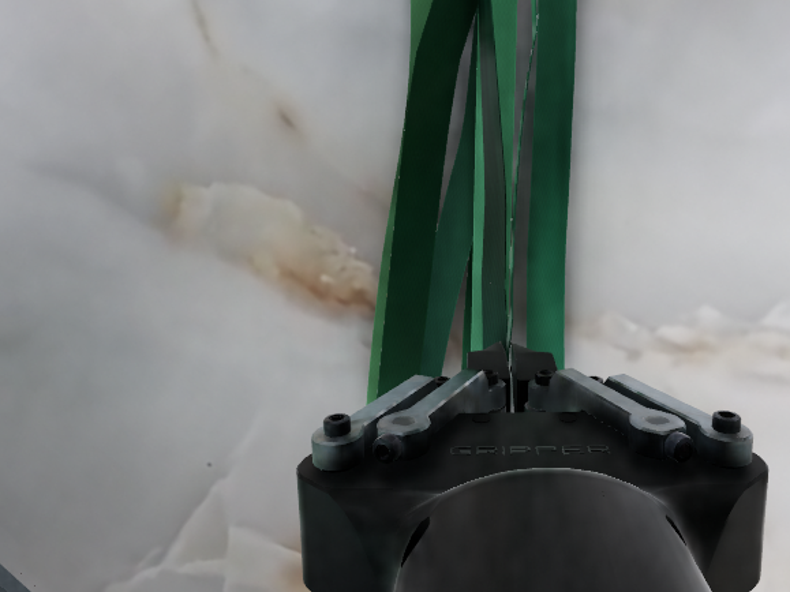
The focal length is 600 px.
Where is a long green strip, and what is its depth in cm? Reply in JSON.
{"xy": [546, 223], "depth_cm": 25.6}
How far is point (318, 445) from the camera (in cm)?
11.6
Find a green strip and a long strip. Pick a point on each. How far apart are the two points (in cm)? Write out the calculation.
Green strip: at (435, 49), depth ≈ 22.1 cm
Long strip: at (497, 202), depth ≈ 22.3 cm
Gap across the image ≈ 6.0 cm
Depth gap = 22.3 − 22.1 = 0.2 cm
Straight-line distance = √(gap across the image² + depth gap²) = √(6.0² + 0.2²) = 6.0 cm
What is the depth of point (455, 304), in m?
0.261
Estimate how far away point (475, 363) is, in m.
0.188
